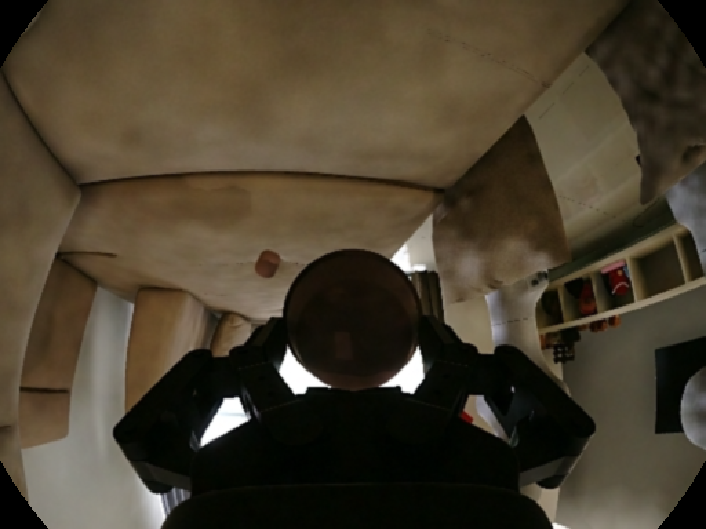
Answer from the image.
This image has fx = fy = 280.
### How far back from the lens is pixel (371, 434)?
6.2 cm

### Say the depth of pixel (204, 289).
79.6 cm

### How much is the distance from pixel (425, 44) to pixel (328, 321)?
23.7 cm

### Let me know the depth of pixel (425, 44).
18.3 cm

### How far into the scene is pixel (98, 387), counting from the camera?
85.8 cm

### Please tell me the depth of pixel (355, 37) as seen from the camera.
18.0 cm

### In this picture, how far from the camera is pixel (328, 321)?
12.1 cm

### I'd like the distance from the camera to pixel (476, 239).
39.3 cm

